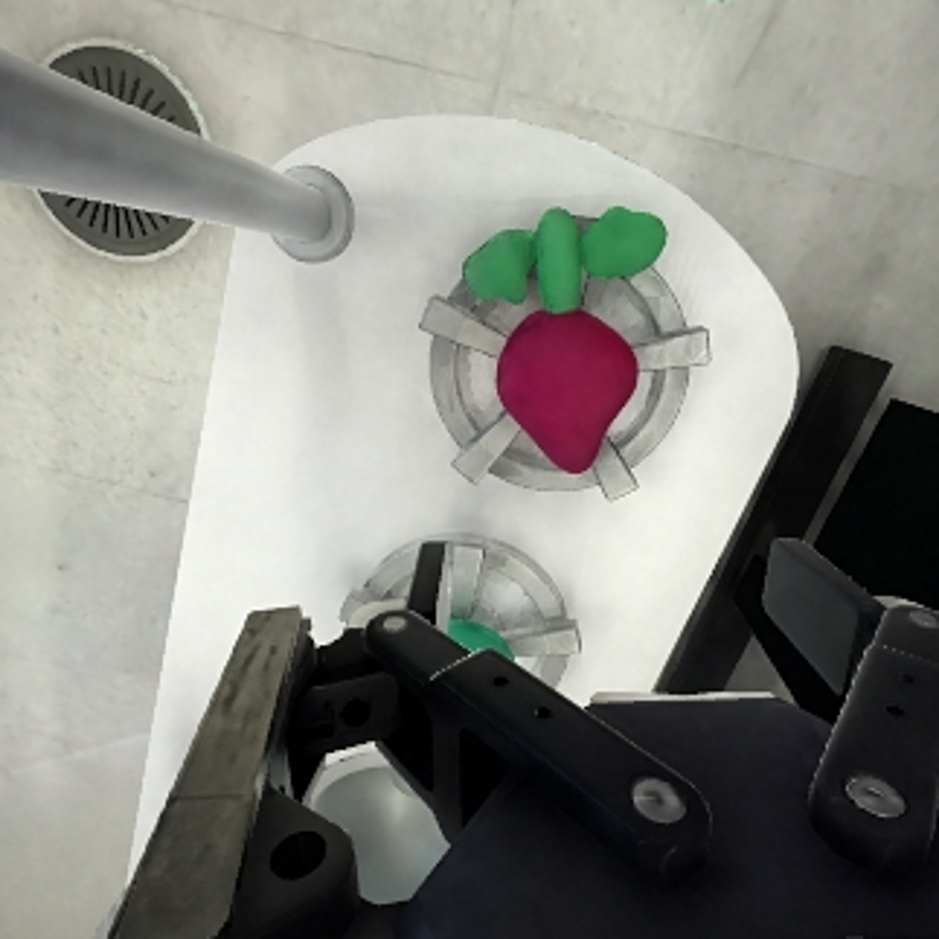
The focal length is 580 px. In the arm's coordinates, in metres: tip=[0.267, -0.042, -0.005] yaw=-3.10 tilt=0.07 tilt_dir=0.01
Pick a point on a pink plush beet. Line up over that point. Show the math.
Pink plush beet: pixel (550, 399)
Where the gripper would land: (573, 455)
Offset right in the picture ≈ -0.011 m
Offset up in the picture ≈ 0.027 m
Picture right, in the arm's axes = (cos(yaw), sin(yaw)) = (cos(-3.10), sin(-3.10)) = (-0.999, -0.042)
Picture up, in the arm's axes = (-sin(yaw), cos(yaw)) = (0.042, -0.999)
Move = offset right * picture right + offset up * picture up = -0.011 * (-0.999, -0.042) + 0.027 * (0.042, -0.999) = (0.012, -0.027) m
Target = tip + move = (0.267, -0.042) + (0.012, -0.027) = (0.279, -0.069) m
Distance to move = sqrt(0.012^2 + (-0.027)^2) = 0.030 m
Lined up to begin with (within 0.02 m)? 0.030 >= 0.02, so no
